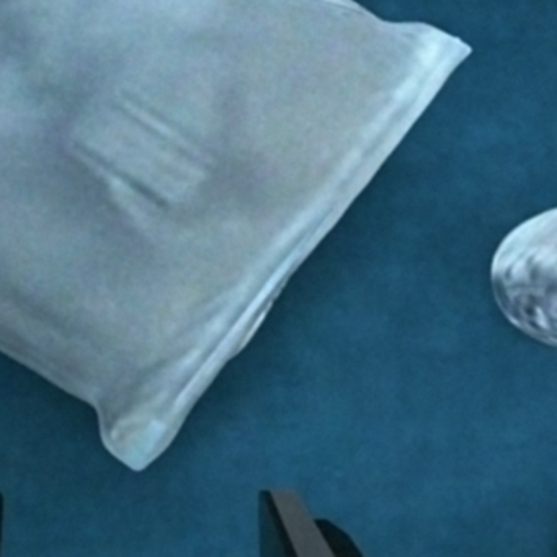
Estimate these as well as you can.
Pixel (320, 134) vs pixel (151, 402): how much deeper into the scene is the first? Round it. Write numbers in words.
Two centimetres.
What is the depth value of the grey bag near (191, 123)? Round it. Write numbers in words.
Twelve centimetres.
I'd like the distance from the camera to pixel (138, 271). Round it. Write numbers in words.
Eleven centimetres.
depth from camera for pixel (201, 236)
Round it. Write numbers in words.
Eleven centimetres.
